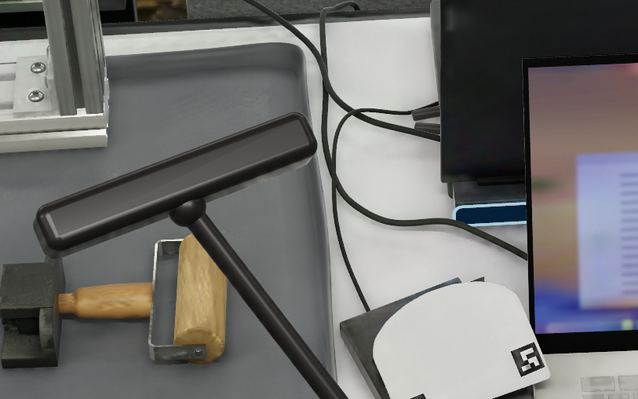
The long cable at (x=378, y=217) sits 2.1 m from the camera.
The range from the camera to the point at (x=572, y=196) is 1.9 m.
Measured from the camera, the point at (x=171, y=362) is 2.0 m away.
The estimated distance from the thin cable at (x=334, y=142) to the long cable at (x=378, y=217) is 0.1 m.
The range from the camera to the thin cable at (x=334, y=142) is 2.1 m.
